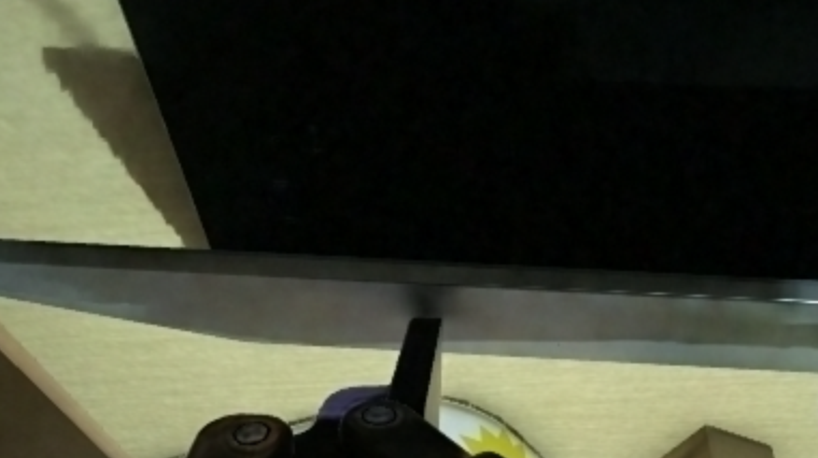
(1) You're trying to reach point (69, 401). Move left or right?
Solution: left
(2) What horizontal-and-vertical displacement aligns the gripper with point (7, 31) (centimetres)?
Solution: 20.4 to the left and 6.2 up
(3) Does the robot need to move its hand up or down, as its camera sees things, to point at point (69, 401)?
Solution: down
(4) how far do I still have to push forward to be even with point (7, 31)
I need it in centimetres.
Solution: 10.7
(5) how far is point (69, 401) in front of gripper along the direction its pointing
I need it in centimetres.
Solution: 20.4
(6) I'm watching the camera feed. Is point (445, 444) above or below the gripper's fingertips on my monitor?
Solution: below
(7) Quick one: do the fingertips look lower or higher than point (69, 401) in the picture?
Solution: higher
